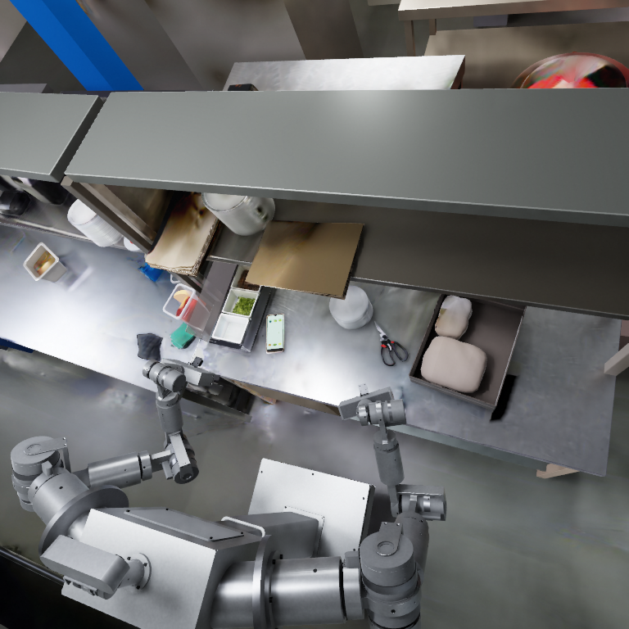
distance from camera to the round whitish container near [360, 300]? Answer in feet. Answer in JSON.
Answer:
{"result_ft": 5}
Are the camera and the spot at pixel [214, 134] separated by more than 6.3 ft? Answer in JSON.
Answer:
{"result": false}
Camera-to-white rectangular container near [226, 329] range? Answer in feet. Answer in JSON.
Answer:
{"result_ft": 6}
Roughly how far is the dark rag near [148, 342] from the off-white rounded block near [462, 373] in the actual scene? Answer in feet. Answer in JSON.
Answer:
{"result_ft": 4}
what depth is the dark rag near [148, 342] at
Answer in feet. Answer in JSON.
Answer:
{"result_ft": 7}
